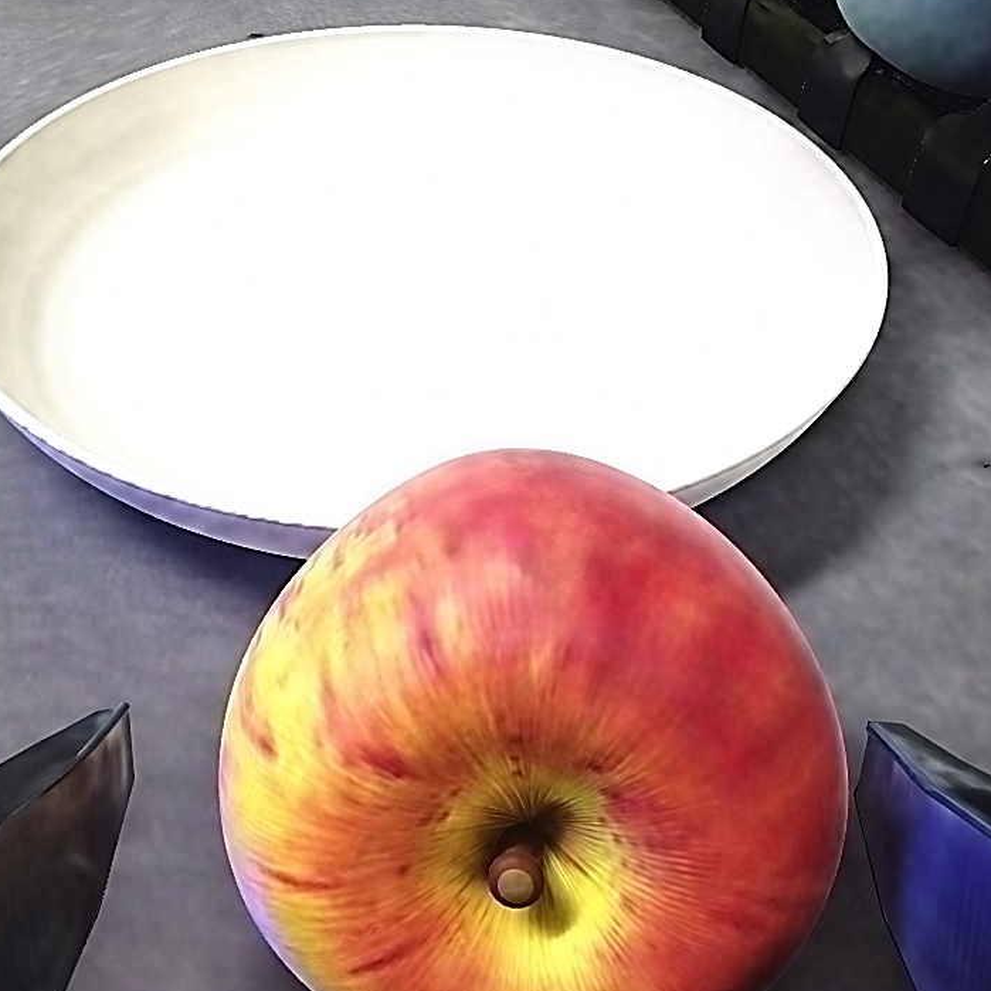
How far would the fingers have to move in a straight line to touch the white plate at (x=169, y=281)? Roughly is fine.
17 cm.

Tell me how much farther the gripper must advance to line up with the point at (x=383, y=101). Roughly is fine.
22 cm.

Forward distance along the gripper's pointing direction, fingertips to the point at (x=240, y=433)? Roughly is fine.
10 cm.

Is the gripper pointing at the point at (x=383, y=101) tightly enough, meaning within 4 cm?
No.

